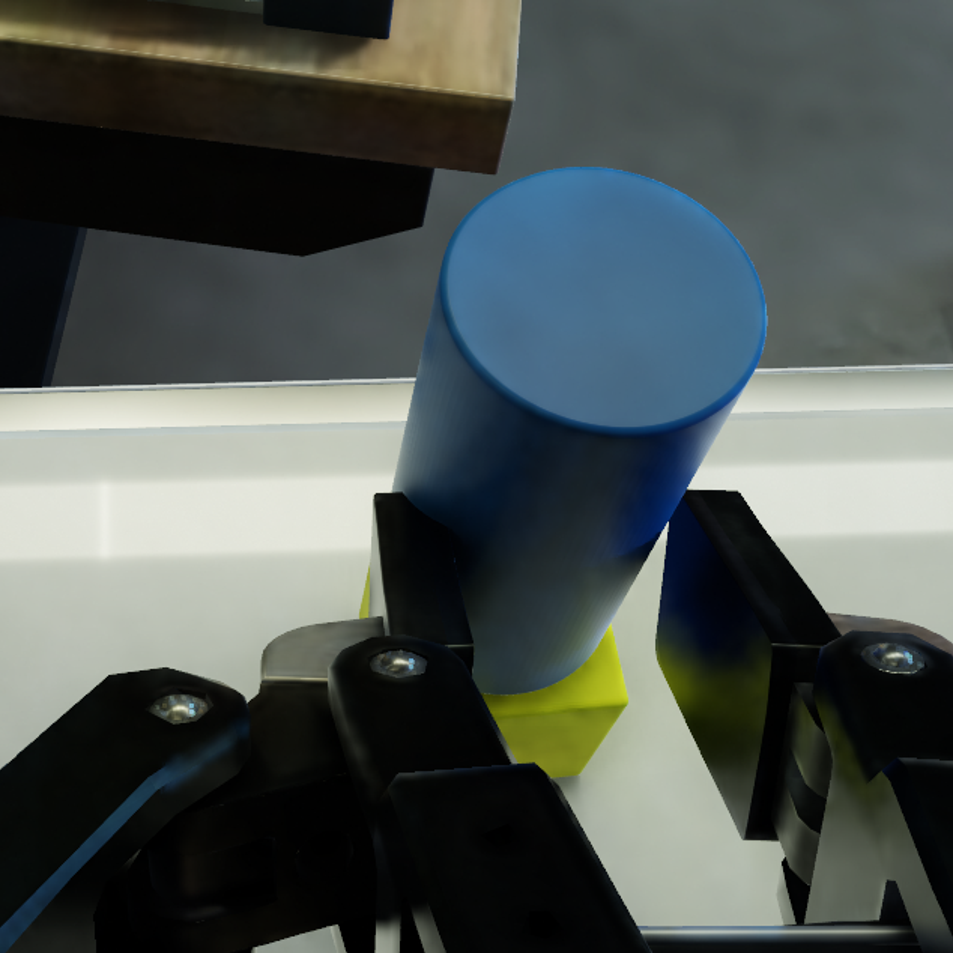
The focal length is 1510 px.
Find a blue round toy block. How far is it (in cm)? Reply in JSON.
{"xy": [553, 295], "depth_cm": 13.6}
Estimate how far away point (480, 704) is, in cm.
11.8
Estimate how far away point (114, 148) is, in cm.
49.2
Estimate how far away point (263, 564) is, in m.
0.223
